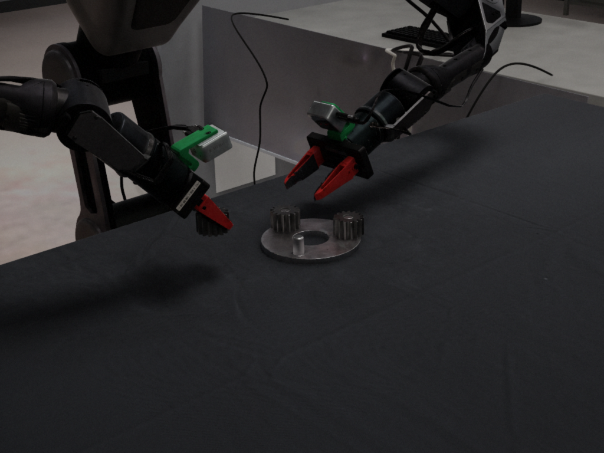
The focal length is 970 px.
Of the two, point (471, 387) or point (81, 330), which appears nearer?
point (471, 387)

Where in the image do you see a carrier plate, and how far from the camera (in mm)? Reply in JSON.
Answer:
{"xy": [288, 252], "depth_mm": 1301}

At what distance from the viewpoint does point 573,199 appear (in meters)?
1.472

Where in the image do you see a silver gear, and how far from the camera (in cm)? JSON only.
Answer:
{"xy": [347, 230], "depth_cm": 133.0}

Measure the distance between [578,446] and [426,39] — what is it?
7.344 ft

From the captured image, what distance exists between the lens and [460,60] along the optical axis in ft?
4.996

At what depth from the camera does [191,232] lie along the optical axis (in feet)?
4.560

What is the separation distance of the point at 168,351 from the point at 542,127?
98.5 centimetres

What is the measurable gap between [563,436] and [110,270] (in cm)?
63.3

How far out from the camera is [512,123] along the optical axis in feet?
5.990

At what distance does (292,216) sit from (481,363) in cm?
40.6

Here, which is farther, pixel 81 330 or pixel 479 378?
pixel 81 330

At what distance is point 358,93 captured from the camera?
2.900 meters

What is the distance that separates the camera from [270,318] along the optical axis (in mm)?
1151

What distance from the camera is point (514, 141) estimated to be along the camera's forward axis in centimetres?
173.0

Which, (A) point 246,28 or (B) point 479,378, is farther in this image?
(A) point 246,28

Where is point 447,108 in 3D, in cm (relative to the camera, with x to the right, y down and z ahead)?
(39.5, -32.1, 264.1)

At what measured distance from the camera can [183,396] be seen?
1.002 m

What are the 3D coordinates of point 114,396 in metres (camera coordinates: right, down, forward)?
(-0.194, 0.176, 1.004)

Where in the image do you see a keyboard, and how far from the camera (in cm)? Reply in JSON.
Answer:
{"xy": [412, 31], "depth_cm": 310.4}
